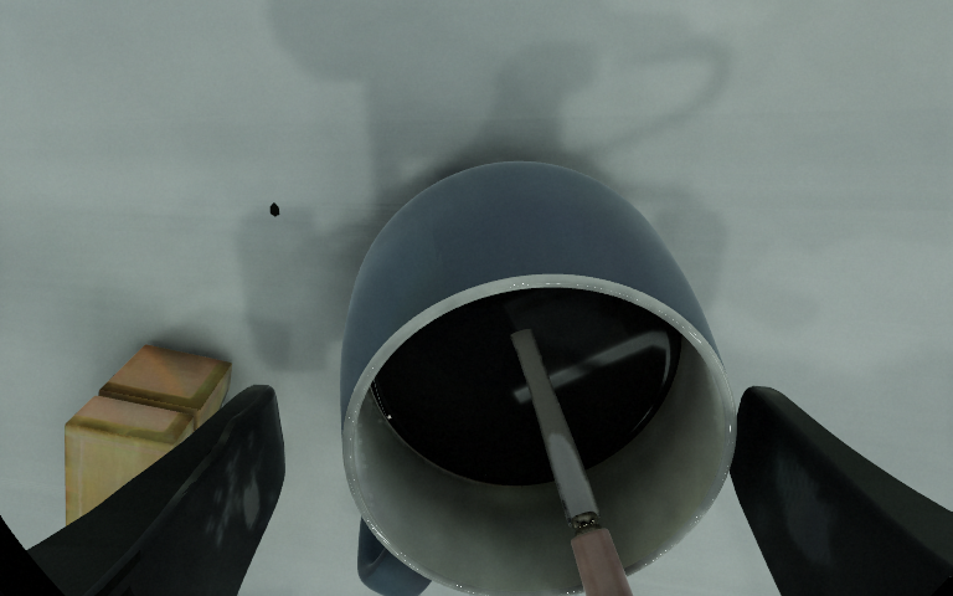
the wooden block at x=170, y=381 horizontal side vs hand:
left
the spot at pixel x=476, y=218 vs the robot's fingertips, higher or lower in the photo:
higher
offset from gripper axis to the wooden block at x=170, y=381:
0.102 m to the left; 0.026 m down
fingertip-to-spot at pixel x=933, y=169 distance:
0.161 m
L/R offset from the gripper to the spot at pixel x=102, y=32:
0.109 m to the left
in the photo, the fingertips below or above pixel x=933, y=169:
below
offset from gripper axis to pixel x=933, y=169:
0.136 m to the right; 0.034 m up
